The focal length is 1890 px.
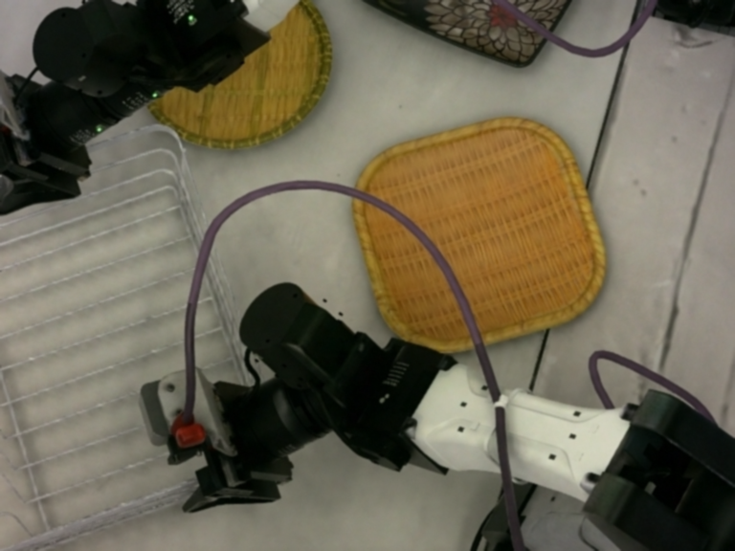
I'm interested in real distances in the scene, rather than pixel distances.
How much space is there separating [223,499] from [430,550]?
0.639 ft

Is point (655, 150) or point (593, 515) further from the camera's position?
point (655, 150)

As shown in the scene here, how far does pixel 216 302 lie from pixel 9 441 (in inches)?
8.47

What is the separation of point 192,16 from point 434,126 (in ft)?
1.08

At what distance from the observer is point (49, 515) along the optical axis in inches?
63.11

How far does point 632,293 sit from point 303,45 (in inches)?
14.90

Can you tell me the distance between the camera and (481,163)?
1.68 metres

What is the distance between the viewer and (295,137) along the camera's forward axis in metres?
1.71

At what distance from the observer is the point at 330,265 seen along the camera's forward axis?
166.7 centimetres

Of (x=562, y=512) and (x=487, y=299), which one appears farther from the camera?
(x=487, y=299)

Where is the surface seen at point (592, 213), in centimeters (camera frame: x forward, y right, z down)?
(164.1, 19.6, -5.4)

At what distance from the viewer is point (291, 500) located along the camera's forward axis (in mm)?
1594

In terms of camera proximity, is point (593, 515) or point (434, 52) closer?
point (593, 515)

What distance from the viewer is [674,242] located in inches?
64.75

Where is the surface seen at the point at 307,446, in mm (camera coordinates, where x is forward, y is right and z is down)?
(1610, -51, 146)

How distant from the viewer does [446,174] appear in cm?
167.7

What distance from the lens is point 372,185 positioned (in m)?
1.67

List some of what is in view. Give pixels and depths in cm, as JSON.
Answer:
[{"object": "white wire dish rack", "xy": [137, 503], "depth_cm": 148.3}]
